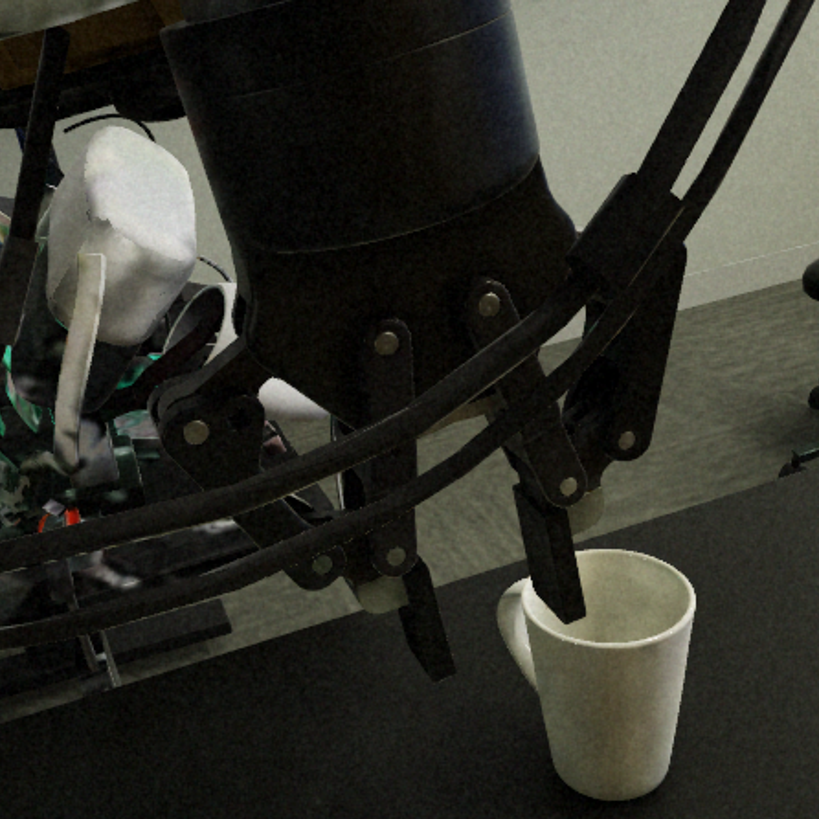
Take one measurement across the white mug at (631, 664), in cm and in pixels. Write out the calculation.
True size: about 8.1 cm
Endpoints: (540, 701), (688, 642)
Apparent size = sqrt((688 - 540)^2 + (701 - 642)^2) = 159 px
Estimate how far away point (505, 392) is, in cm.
25.7
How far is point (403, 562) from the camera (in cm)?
26.9
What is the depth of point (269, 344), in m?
0.241
